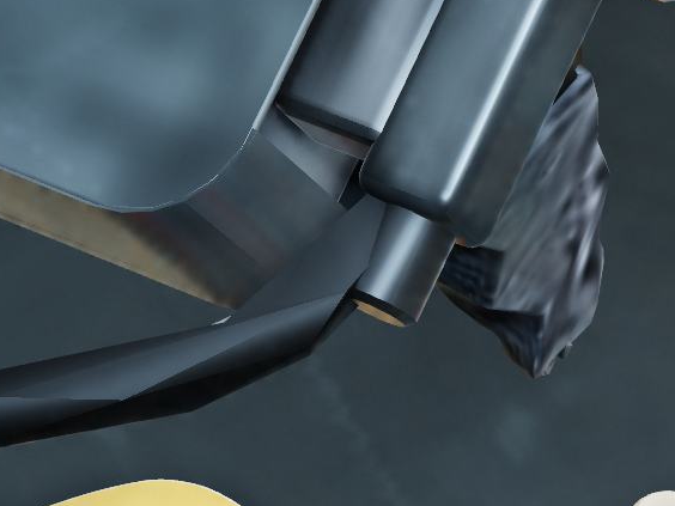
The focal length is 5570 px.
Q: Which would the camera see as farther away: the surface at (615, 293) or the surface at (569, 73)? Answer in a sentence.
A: That would be the surface at (615, 293).
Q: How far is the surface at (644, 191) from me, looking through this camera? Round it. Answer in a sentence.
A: The camera is 70 centimeters from the surface at (644, 191).
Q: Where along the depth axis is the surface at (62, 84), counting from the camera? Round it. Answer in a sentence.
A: It's roughly 39 centimeters from the lens.
